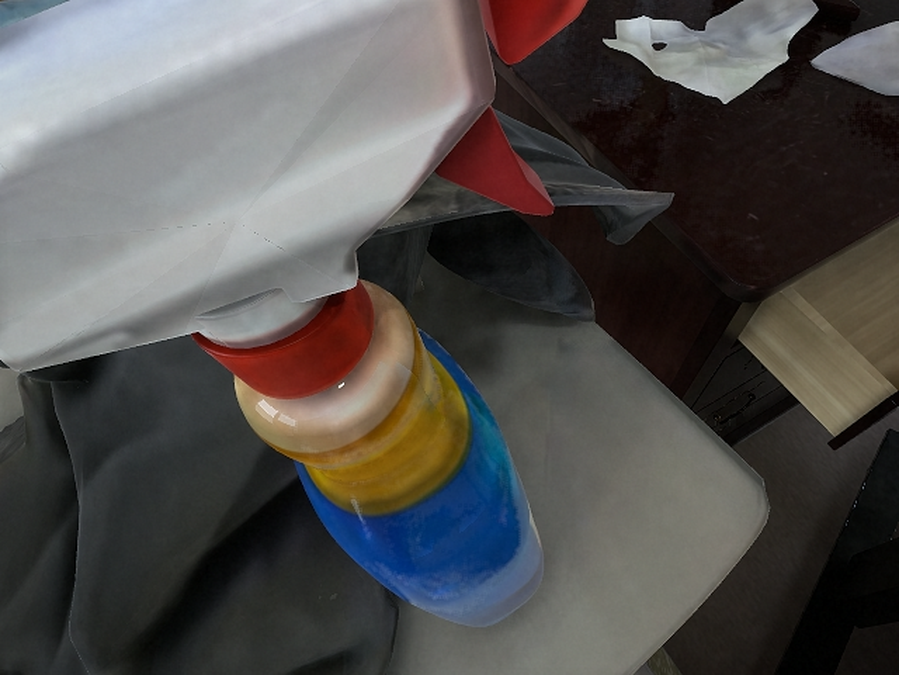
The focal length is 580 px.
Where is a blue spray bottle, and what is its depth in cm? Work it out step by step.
Position in the image: (464, 504)
Endpoints: (326, 528), (488, 407)
Apparent span = √((488 − 326)² + (528 − 407)²) = 202 px
Real span ≈ 5.7 cm
Depth = focal length × real span / apparent span = 580 × 5.7 / 202 = 16.4 cm
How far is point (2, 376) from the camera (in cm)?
38.1
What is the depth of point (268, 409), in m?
0.120
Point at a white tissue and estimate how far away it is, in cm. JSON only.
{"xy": [736, 54], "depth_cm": 56.2}
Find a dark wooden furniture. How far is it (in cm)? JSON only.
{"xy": [736, 400], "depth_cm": 79.1}
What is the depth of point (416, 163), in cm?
8.0
